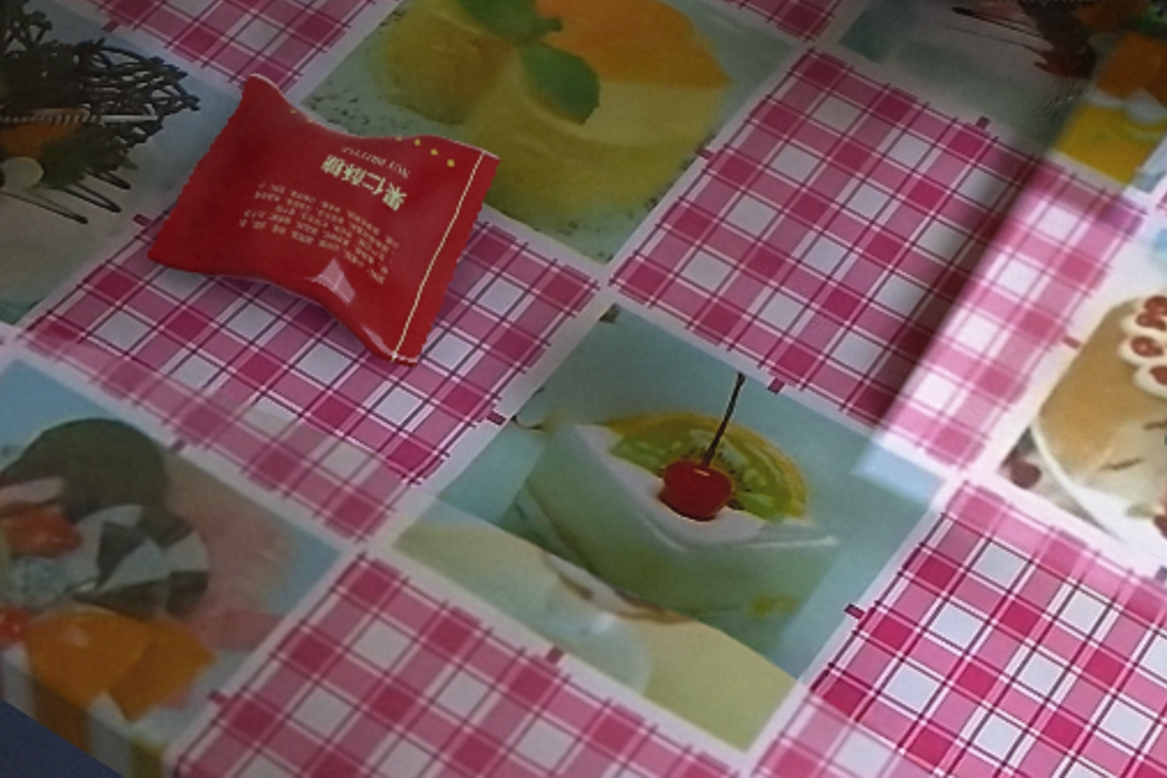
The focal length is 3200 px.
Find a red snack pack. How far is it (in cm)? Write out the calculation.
Position in the image: (374, 248)
Opposite edges: (203, 156), (456, 264)
Size in pixels = √((456 − 203)² + (264 − 156)²) = 275 px
Actual size ≈ 8.5 cm
Depth = focal length × actual size ÷ size in pixels = 3200 × 8.5 ÷ 275 = 98.9 cm
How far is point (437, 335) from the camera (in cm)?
95.8
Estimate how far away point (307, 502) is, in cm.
90.5
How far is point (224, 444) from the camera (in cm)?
91.7
